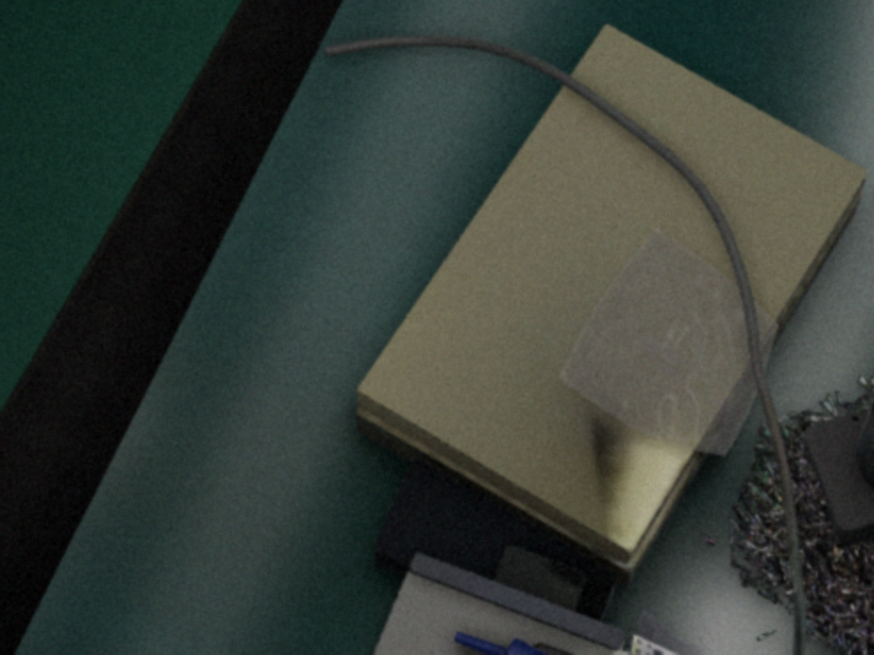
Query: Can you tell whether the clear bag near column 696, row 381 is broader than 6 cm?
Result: Yes
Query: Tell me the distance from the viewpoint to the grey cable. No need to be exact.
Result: 178 cm
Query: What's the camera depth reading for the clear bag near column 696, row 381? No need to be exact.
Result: 179 cm
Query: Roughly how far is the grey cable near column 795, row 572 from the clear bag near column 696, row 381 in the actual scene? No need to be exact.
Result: 13 cm
